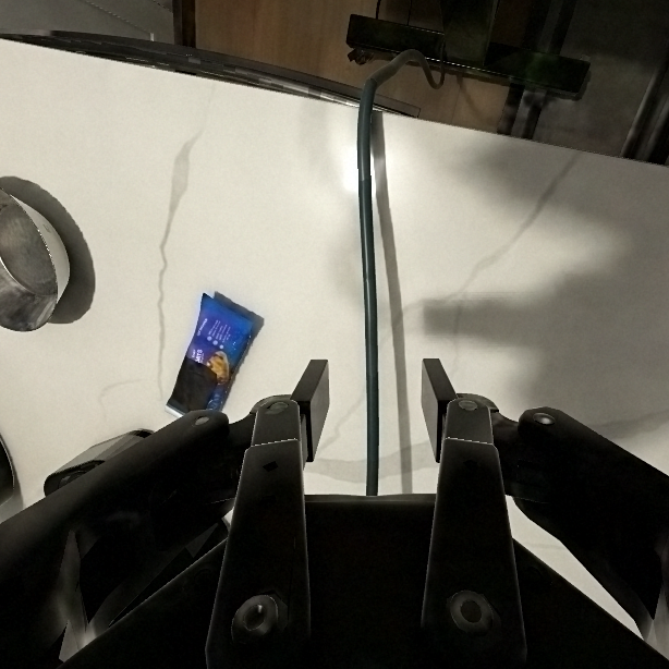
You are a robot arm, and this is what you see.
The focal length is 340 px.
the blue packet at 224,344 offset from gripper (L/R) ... 0.12 m left.
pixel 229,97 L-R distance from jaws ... 0.10 m left.
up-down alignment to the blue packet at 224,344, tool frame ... 0.03 m down.
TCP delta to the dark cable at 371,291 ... 0.00 m left / 0.02 m up / 0.07 m forward.
